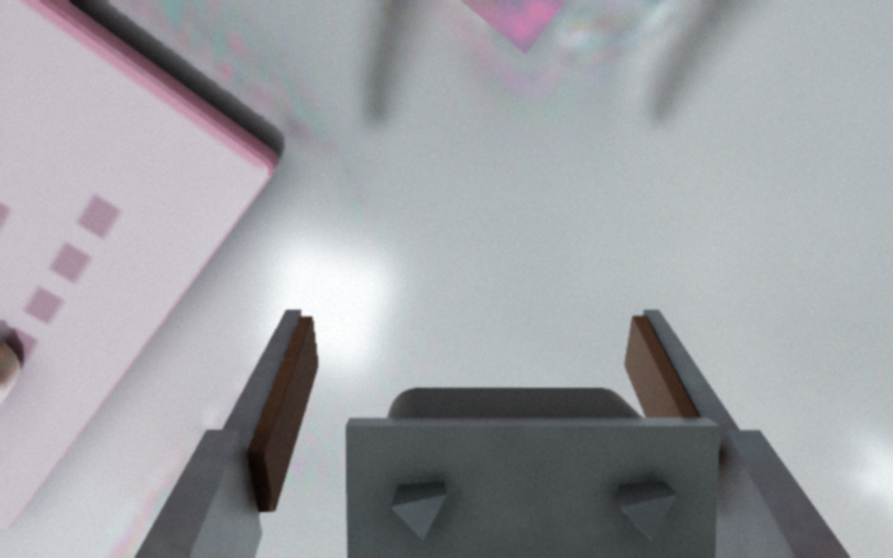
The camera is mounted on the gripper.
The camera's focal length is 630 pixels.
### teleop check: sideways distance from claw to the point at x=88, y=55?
103 mm to the left.

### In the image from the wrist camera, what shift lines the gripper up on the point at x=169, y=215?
92 mm to the left, 11 mm up.

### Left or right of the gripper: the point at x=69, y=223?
Left.

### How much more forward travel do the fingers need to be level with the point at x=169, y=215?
52 mm.

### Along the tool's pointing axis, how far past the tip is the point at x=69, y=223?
52 mm.

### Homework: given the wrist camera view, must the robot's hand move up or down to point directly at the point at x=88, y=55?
Up.

